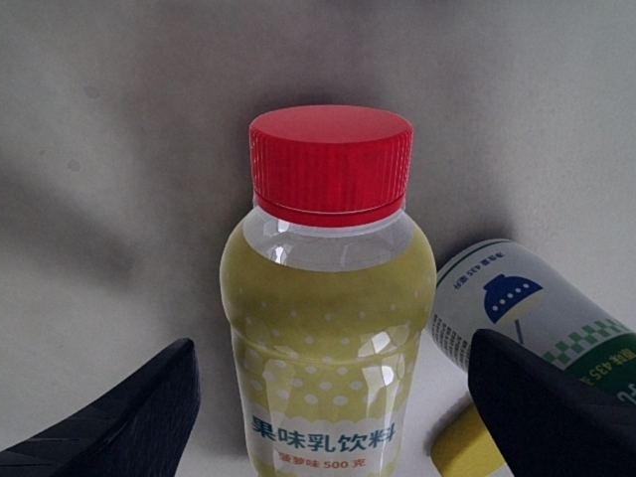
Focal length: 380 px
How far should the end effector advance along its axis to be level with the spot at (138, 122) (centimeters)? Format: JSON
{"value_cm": 1.0}
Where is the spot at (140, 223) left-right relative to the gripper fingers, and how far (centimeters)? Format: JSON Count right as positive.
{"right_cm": -6.1}
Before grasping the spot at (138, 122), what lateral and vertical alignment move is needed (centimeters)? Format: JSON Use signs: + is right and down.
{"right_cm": -5.5, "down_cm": -7.1}
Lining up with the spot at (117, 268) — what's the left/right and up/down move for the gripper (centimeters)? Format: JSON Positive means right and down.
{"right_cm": -7.1, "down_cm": -2.5}
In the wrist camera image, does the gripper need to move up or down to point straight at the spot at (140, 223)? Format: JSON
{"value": "up"}
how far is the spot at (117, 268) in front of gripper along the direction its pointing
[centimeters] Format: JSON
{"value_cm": 1.4}
